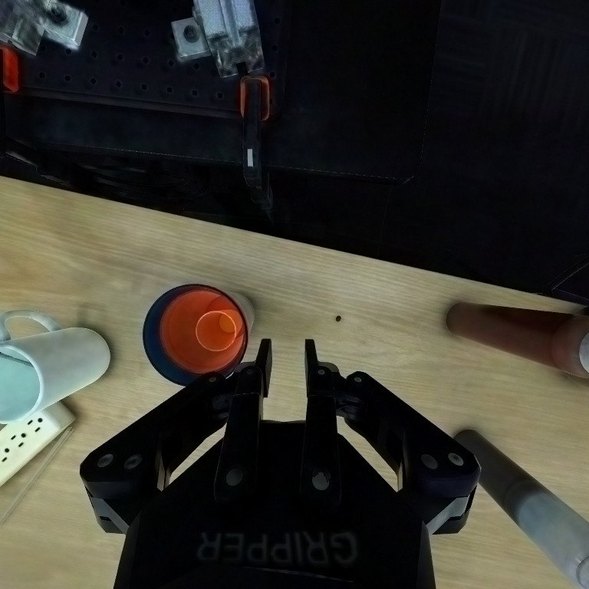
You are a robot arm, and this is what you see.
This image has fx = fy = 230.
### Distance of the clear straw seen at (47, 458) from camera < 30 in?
yes

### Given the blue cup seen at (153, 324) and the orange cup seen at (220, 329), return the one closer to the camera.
blue cup

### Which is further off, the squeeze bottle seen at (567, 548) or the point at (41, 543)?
point at (41, 543)

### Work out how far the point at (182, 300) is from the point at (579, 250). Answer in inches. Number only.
36.2

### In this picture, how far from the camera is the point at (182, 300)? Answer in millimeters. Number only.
210

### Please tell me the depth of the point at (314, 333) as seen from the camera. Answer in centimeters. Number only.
30.8

